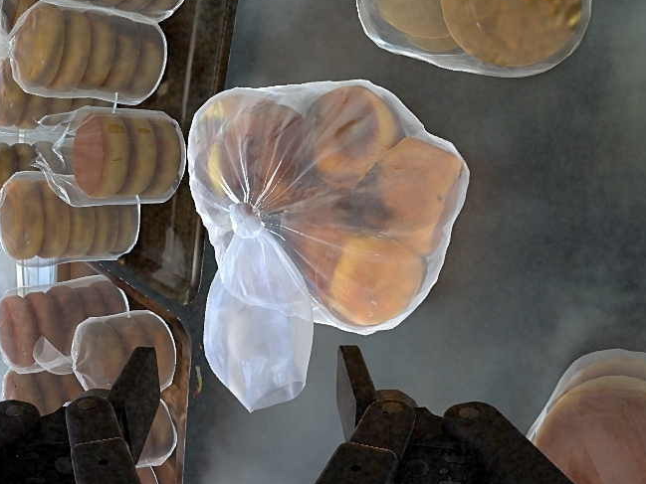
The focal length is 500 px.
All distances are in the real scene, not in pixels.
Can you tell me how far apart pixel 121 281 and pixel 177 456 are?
0.190 m

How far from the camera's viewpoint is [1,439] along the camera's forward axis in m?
0.090

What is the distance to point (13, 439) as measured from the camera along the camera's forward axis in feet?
0.306

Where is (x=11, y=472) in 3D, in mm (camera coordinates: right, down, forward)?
(-78, 60, 99)

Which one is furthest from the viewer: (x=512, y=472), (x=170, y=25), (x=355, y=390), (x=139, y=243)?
(x=139, y=243)

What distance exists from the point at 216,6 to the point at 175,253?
0.744 ft

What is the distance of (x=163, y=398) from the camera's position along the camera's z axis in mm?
483

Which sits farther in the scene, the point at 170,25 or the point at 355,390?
the point at 170,25

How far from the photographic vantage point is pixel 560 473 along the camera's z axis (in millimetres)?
87

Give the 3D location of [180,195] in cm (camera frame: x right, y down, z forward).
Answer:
(-12.8, -4.2, 43.5)

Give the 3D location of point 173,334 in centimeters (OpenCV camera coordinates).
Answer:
(-14.3, 9.0, 46.0)

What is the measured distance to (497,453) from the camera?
3.76 inches

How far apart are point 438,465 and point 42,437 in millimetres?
96

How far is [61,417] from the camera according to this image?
11.0 centimetres

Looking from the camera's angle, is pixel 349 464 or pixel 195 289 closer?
pixel 349 464

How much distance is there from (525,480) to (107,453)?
83 mm

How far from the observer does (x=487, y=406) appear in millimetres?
114

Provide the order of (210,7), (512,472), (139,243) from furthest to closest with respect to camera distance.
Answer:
(139,243) → (210,7) → (512,472)

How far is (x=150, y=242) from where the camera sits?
0.472 m

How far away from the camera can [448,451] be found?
108 millimetres
